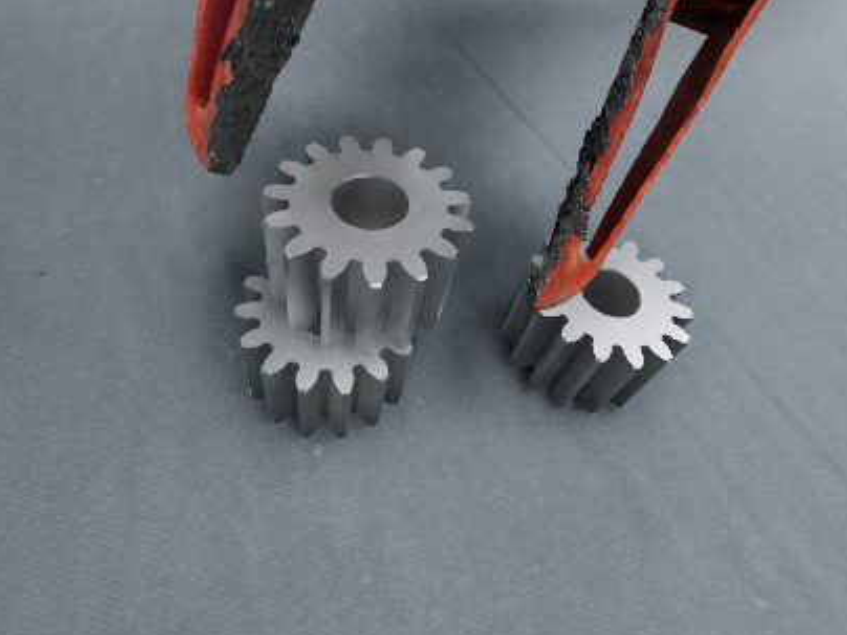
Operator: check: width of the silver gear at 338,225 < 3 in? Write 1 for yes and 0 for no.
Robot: 1
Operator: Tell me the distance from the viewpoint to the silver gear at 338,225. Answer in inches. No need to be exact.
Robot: It's roughly 4 in from the lens.
